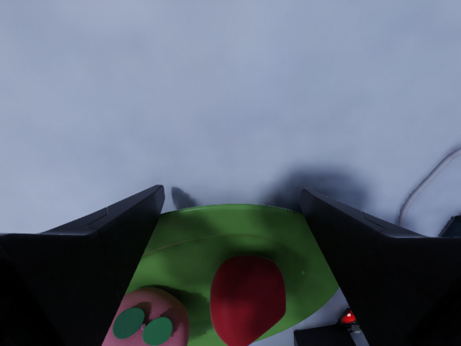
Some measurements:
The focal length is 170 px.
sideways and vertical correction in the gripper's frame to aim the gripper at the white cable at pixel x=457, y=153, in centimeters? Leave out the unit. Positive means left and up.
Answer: (-14.6, 2.3)
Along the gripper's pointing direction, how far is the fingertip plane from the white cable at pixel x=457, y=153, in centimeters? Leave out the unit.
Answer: 0.6
